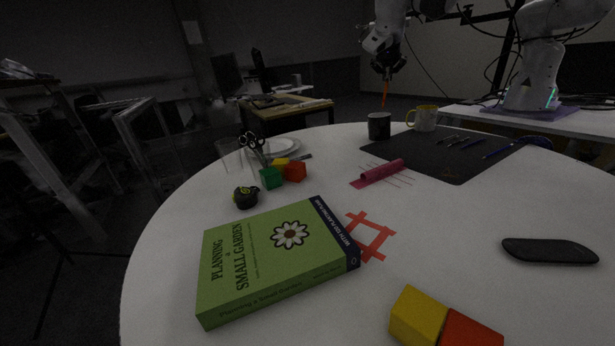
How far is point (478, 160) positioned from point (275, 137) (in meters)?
0.765

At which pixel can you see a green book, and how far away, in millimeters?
[257, 259], 354 millimeters

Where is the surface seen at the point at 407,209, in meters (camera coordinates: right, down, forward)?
(0.229, 0.085, 0.487)

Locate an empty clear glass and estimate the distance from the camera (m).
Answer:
(232, 146), 0.688 m

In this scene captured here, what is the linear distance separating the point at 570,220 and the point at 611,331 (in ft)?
0.759

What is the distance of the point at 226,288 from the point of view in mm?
312

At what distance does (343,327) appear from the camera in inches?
11.43

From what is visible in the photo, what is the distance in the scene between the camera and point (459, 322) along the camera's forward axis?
237 millimetres

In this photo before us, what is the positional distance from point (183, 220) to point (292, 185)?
300 millimetres

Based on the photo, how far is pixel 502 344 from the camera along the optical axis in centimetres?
21.7

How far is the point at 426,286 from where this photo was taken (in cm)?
32.7

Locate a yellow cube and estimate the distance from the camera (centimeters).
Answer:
(414,315), 24.9 centimeters

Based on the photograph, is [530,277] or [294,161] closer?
[530,277]

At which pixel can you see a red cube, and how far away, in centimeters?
(295, 173), 63.3 centimeters

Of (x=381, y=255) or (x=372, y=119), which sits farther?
(x=372, y=119)

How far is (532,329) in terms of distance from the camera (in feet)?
0.872

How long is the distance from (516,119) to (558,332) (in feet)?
2.961

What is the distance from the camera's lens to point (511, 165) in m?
0.606

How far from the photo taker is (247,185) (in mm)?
671

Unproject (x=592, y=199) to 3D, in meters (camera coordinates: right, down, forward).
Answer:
(0.605, 0.057, 0.452)

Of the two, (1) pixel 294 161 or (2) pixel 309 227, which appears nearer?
(2) pixel 309 227
